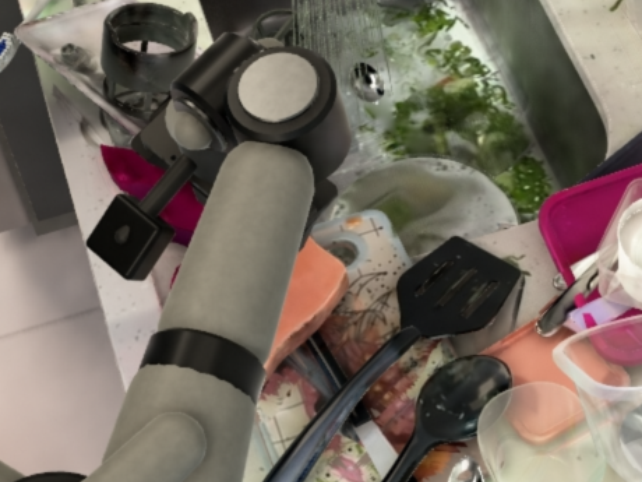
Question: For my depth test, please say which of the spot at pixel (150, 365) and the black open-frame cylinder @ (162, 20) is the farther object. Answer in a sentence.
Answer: Depth comparison of the spot at pixel (150, 365) and the black open-frame cylinder @ (162, 20): the farther is the black open-frame cylinder @ (162, 20).

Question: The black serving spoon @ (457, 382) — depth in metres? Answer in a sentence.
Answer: The depth of the black serving spoon @ (457, 382) is 1.19 m.

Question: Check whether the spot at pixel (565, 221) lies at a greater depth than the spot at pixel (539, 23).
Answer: No

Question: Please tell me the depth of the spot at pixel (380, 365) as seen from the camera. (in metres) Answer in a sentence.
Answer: The image puts the spot at pixel (380, 365) at a depth of 1.18 m.

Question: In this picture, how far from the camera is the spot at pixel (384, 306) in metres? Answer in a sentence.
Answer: In camera coordinates, the spot at pixel (384, 306) has a depth of 1.24 m.

